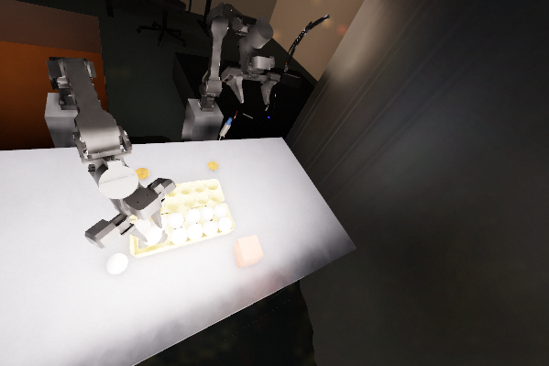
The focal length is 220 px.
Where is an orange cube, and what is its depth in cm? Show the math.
Pixel: (250, 246)
Edges: (234, 254), (261, 247)
Size in the image = √((261 - 234)² + (254 - 247)²) = 28 px
Actual size ≈ 7.8 cm
Depth = focal length · actual size / size in the image = 220 · 7.8 / 28 = 61.3 cm
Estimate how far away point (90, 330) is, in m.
0.436
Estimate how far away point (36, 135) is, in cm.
106.0
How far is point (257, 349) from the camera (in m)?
1.103
